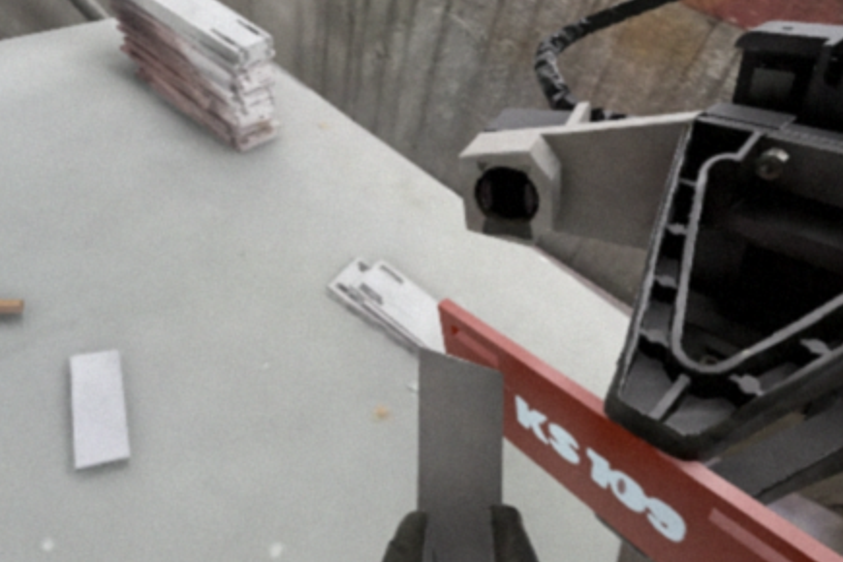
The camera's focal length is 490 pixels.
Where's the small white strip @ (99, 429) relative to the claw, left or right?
Left
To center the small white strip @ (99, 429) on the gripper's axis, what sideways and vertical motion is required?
Left: 12.4 cm / down: 4.0 cm
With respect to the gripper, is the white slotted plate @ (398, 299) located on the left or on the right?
Left
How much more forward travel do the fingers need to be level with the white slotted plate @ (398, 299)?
16.3 cm
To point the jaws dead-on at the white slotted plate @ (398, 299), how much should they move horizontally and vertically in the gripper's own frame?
Left: 3.2 cm / down: 4.0 cm
